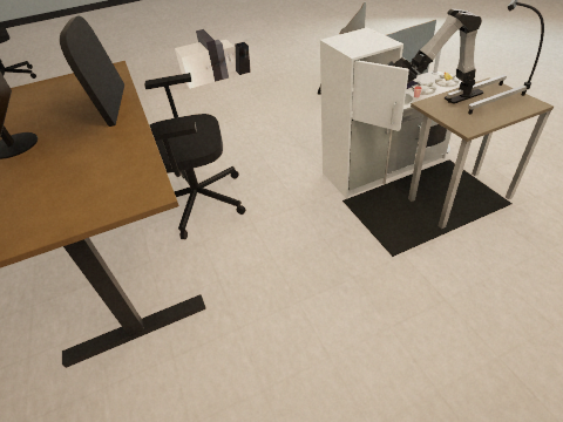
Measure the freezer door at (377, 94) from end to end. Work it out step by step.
True size ≈ 30.5 cm
Endpoints: (373, 125), (382, 64)
Apparent size = √((382 − 373)² + (125 − 64)²) = 62 px
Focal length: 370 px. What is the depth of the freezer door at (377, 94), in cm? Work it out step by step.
Distance = focal length × true size ÷ apparent size = 370 × 30.5 ÷ 62 = 182.0 cm
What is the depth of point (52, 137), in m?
1.72
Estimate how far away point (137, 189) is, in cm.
137.2
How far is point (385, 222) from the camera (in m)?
2.15
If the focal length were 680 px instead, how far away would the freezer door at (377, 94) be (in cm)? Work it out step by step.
Distance = focal length × true size ÷ apparent size = 680 × 30.5 ÷ 62 = 334.5 cm
